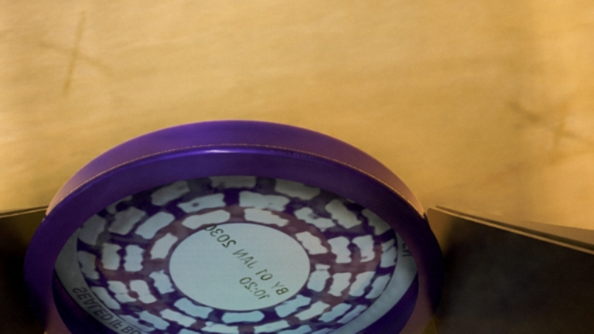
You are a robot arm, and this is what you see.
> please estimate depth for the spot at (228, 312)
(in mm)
Approximately 116 millimetres
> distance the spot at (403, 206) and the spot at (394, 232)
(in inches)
Approximately 0.7 inches
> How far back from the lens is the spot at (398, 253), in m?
Approximately 0.108 metres
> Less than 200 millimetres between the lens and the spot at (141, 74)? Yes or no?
Yes
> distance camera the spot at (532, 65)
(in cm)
Approximately 14.4 centimetres
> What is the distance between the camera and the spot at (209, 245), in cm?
Approximately 10.3 centimetres
